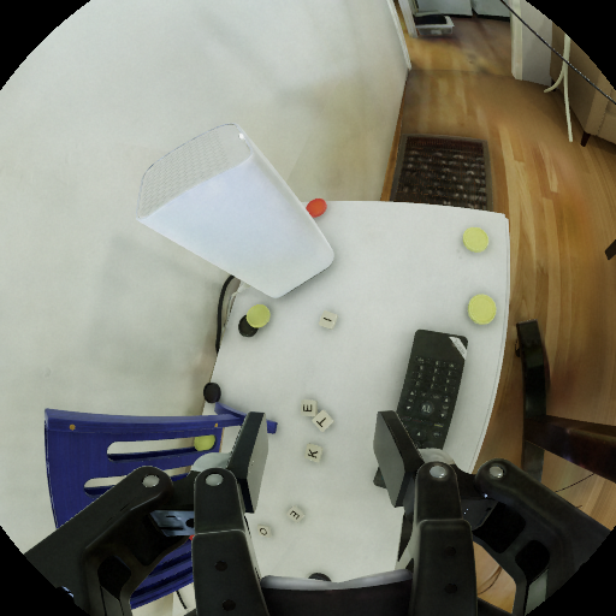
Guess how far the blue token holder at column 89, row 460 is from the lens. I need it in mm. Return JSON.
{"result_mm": 124}
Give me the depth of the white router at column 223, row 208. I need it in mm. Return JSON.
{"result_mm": 181}
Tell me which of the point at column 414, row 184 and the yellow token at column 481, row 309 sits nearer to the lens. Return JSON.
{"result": "yellow token at column 481, row 309"}
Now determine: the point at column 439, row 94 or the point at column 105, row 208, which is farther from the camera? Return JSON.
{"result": "point at column 439, row 94"}
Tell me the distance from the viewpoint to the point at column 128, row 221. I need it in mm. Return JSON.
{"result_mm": 245}
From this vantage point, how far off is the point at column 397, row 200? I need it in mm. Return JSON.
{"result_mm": 1011}
